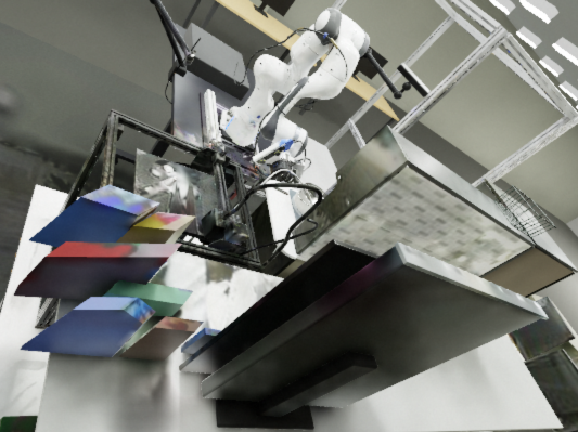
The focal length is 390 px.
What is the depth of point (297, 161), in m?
1.40
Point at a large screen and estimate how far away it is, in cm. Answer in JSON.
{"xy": [411, 303], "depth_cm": 49.2}
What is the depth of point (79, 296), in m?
0.64
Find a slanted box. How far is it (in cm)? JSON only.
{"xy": [93, 276], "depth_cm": 60.3}
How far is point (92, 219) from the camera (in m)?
0.64
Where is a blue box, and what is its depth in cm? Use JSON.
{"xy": [93, 317], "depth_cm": 51.7}
